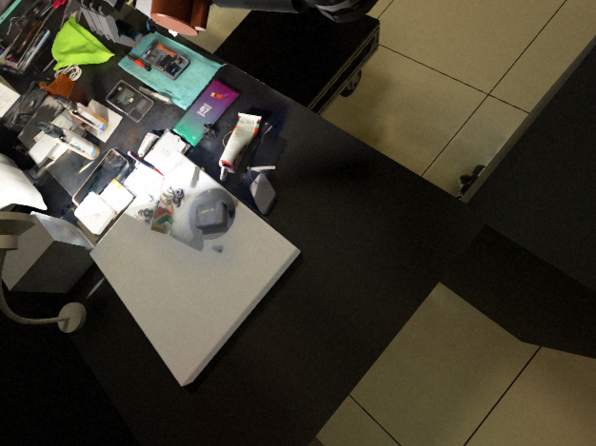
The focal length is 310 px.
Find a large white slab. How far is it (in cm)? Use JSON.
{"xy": [203, 296], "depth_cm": 59.5}
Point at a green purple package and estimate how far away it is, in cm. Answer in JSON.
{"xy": [194, 118], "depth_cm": 75.2}
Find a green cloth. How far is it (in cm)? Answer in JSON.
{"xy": [68, 44], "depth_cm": 95.6}
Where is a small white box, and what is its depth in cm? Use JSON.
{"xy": [92, 209], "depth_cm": 70.7}
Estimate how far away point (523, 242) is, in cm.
54.5
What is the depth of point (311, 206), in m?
0.628
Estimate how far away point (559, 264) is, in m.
0.523
